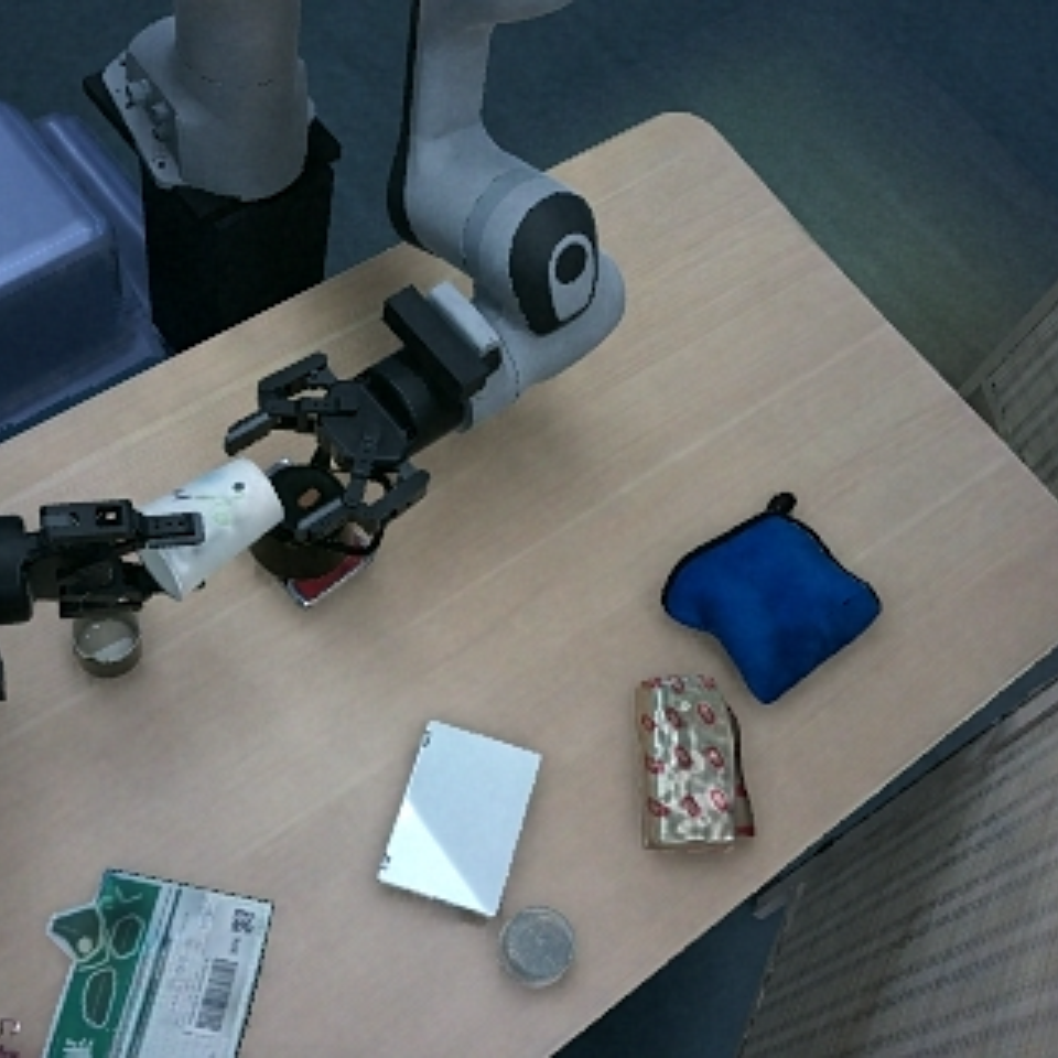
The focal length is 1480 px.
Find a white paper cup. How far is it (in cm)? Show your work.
Position in the image: (223, 507)
Endpoints: (179, 489), (233, 558)
Span in the image = sqrt((233 - 179)^2 + (558 - 489)^2) = 88 px
Actual span: about 6.1 cm
Depth = focal length * actual span / span in the image = 1480 * 6.1 / 88 = 102.6 cm
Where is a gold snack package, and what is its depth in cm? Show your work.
Position in the image: (695, 712)
Endpoints: (689, 674), (698, 852)
Span in the image = sqrt((698 - 689)^2 + (852 - 674)^2) = 178 px
Actual span: about 15.3 cm
Depth = focal length * actual span / span in the image = 1480 * 15.3 / 178 = 127.2 cm
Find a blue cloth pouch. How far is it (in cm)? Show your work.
Position in the image: (778, 593)
Endpoints: (717, 538), (823, 662)
Span in the image = sqrt((823 - 717)^2 + (662 - 538)^2) = 163 px
Actual span: about 14.8 cm
Depth = focal length * actual span / span in the image = 1480 * 14.8 / 163 = 134.4 cm
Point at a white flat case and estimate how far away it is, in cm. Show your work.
Position in the image: (451, 818)
Endpoints: (435, 899), (488, 737)
Span in the image = sqrt((488 - 435)^2 + (899 - 737)^2) = 170 px
Actual span: about 14.1 cm
Depth = focal length * actual span / span in the image = 1480 * 14.1 / 170 = 122.8 cm
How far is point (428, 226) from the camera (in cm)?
112.8
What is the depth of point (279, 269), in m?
1.58
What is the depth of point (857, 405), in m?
1.48
